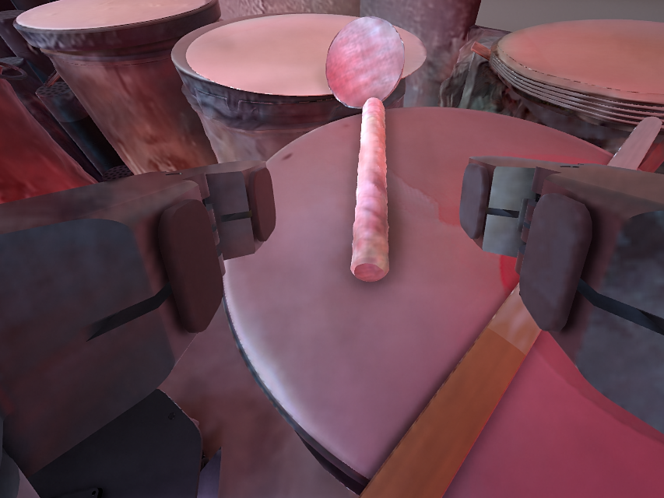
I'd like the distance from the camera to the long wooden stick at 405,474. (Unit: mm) The long wooden stick at 405,474 sits 122 mm from the camera.
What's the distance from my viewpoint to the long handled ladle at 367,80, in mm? The range from the camera to the long handled ladle at 367,80 is 327 mm.
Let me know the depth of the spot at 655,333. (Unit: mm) The spot at 655,333 has a depth from the camera of 42 mm.
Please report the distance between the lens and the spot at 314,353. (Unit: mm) The distance between the lens and the spot at 314,353 is 165 mm.
